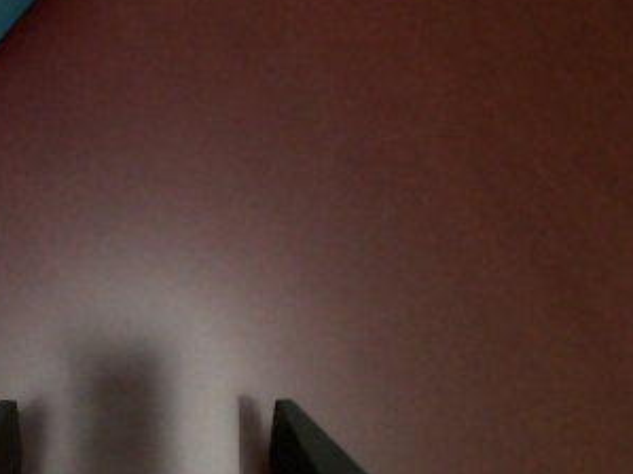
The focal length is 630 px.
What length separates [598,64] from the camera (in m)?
0.206

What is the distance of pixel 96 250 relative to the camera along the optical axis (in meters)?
0.150

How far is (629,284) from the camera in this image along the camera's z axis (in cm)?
18.7

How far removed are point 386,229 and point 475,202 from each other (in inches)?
1.05

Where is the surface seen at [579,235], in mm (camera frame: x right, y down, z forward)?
(67, -1, 187)

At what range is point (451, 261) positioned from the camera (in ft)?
0.575

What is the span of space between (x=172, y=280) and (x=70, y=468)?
0.049 m

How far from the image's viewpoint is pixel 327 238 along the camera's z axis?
16.8 cm

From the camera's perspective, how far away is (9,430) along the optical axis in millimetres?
93

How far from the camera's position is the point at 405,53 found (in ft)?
0.625

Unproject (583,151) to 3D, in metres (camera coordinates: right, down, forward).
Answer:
(0.072, -0.025, 0.196)

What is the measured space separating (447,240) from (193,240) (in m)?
0.067

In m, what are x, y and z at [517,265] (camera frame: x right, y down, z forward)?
(0.050, 0.007, 0.180)

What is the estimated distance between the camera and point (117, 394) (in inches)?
5.61

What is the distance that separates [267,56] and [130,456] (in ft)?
0.368

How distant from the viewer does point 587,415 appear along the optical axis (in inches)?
6.81

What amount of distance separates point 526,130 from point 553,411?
76mm
